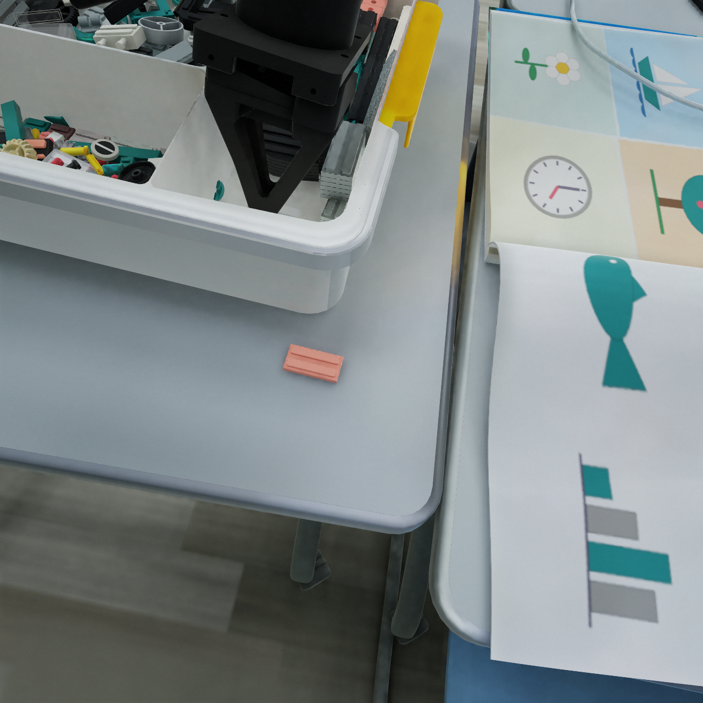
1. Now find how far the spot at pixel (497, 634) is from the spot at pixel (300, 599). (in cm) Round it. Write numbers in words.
Sixty-four centimetres
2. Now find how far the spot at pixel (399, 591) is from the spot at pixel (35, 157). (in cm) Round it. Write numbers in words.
Seventy-six centimetres
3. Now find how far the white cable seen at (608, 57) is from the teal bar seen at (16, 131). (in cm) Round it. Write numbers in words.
Forty-three centimetres
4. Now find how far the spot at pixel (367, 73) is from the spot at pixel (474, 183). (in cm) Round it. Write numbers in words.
Eleven centimetres
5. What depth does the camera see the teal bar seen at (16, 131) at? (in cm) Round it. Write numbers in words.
Thirty-three centimetres
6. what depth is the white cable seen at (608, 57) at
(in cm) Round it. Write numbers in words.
Forty-two centimetres
